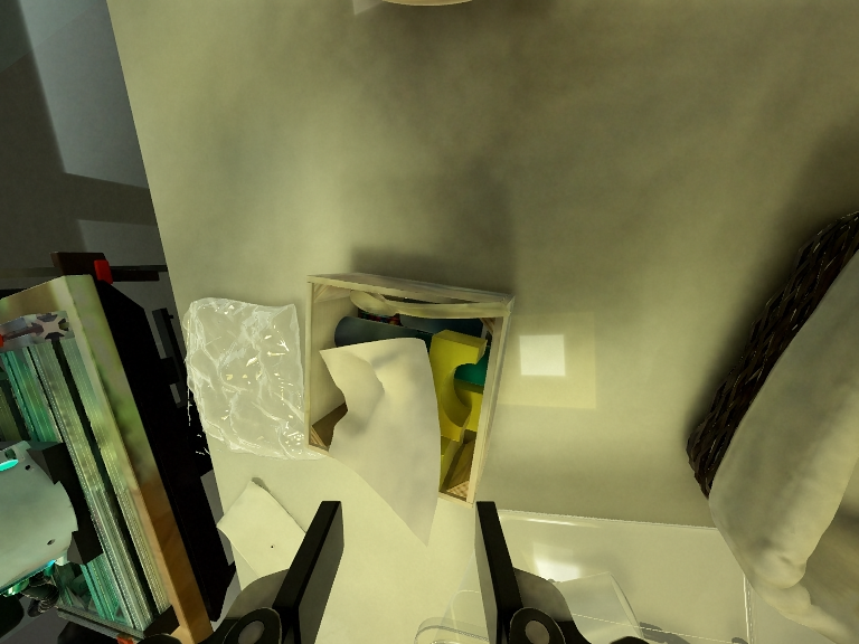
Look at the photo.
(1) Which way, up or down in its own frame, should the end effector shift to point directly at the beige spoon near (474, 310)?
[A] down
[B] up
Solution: B
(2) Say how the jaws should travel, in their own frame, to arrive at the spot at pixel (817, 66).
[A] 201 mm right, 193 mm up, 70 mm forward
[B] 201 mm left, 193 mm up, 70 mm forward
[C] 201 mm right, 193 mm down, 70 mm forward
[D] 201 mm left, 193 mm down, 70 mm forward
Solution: A
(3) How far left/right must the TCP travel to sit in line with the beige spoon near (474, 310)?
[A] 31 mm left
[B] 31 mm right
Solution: B
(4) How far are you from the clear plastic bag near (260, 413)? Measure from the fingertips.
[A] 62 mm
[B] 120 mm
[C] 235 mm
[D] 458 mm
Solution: C
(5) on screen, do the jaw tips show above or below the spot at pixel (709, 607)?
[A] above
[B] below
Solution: A
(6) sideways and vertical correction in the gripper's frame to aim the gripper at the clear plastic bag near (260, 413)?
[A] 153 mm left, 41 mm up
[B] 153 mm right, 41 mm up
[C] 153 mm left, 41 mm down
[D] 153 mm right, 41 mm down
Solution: C
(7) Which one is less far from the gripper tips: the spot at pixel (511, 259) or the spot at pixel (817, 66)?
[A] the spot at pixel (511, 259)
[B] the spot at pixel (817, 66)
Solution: A
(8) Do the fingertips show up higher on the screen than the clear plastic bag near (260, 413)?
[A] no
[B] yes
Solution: A
